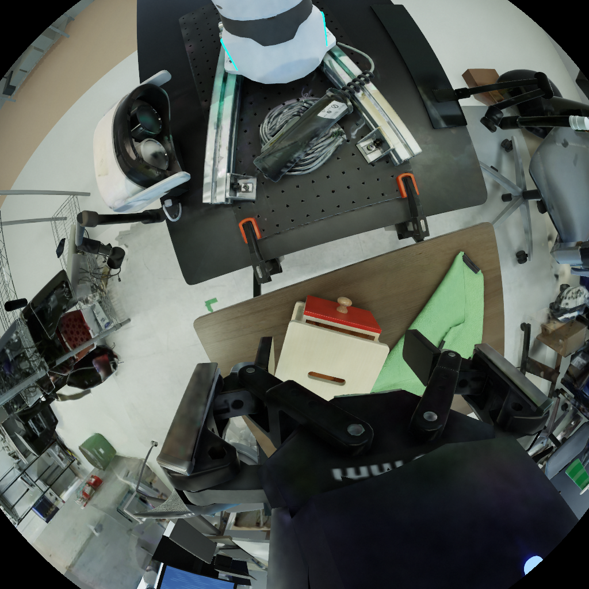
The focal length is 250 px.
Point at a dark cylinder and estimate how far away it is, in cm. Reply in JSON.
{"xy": [295, 135], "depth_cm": 30.3}
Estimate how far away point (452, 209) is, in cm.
36.1
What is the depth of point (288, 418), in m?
0.090
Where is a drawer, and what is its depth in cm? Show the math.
Pixel: (330, 314)
Edges: (304, 304), (377, 324)
Apparent span = √((377 - 304)² + (324 - 304)²) = 76 px
True span ≈ 11.4 cm
Depth = focal length × true span / apparent span = 250 × 11.4 / 76 = 37.5 cm
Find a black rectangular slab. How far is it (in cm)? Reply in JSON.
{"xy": [423, 75], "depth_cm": 28.9}
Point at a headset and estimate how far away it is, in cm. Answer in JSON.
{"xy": [142, 176], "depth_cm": 23.2}
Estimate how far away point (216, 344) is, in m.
0.482
